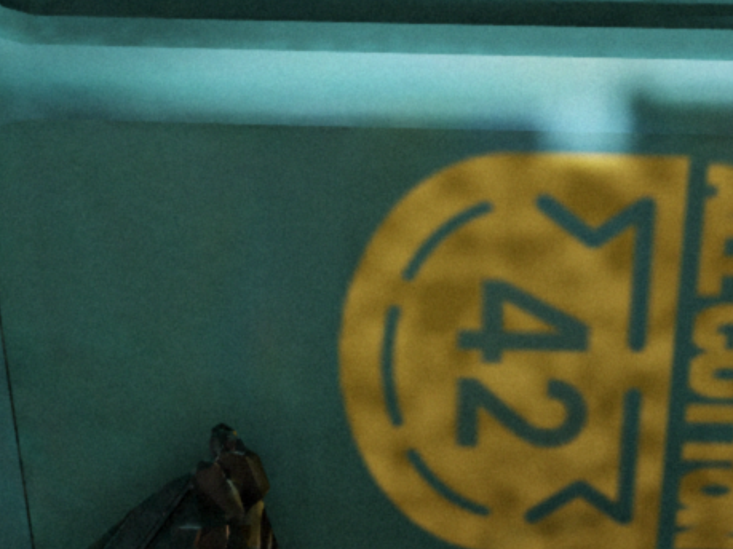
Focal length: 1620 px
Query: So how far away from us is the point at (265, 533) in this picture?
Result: About 102 millimetres.
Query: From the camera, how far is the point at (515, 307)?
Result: About 109 millimetres.
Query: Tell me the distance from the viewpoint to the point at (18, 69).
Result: About 104 millimetres.
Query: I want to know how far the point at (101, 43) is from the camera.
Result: About 102 millimetres.
